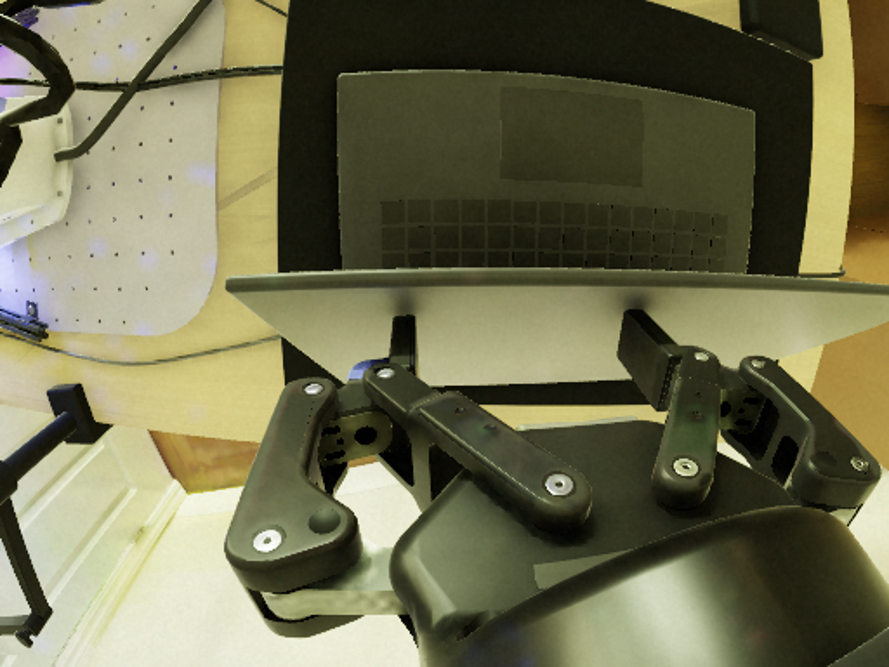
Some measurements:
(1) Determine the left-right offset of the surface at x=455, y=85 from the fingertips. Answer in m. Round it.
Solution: Left by 0.01 meters.
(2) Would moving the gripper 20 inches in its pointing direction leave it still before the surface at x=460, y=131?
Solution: No.
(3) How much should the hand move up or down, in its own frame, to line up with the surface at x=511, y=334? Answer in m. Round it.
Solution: Down by 0.01 meters.
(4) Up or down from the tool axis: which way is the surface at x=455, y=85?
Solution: Up.
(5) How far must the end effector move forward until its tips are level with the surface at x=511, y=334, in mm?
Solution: 14 millimeters.
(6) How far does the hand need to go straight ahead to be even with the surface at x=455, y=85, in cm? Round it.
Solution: 18 centimeters.
